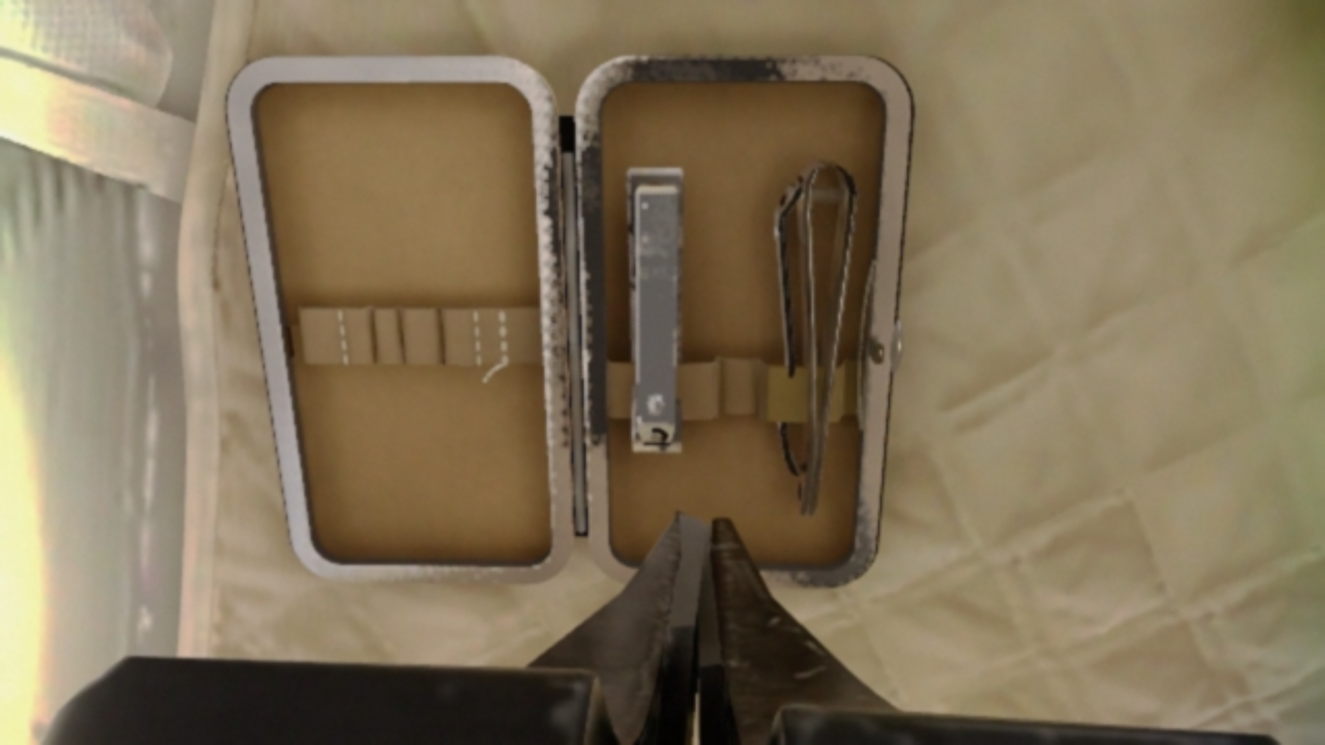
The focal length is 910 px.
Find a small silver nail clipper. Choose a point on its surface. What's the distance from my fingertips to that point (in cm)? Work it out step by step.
Where the fingertips would meet: at (699, 511), depth ≈ 14.4 cm
Small silver nail clipper: at (649, 398), depth ≈ 17.5 cm
Ahead = object depth - fingertip depth = 17.5 - 14.4 = 3.1 cm
Right of the fingertips ≈ -0.8 cm
Down from the fingertips ≈ -1.7 cm
Straight-line distance = √(ahead² + right² + down²) = √(3.1² + (-0.8)² + (-1.7)²) = 3.6 cm
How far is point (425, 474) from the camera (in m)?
0.192
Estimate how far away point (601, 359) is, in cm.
17.7
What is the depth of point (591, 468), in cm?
18.5
